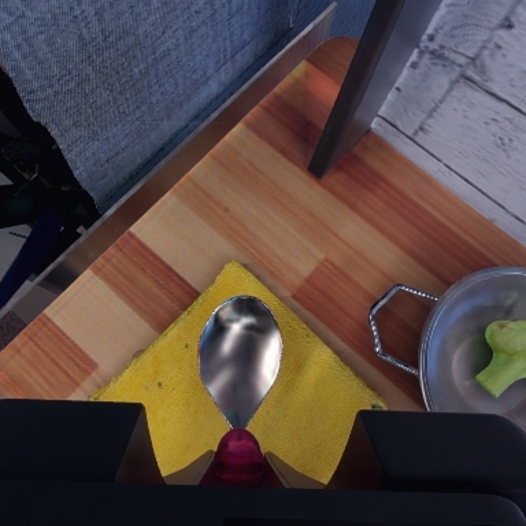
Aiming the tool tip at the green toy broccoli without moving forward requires 126 mm right and 6 mm up.
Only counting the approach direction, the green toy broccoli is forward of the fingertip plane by 49 mm.
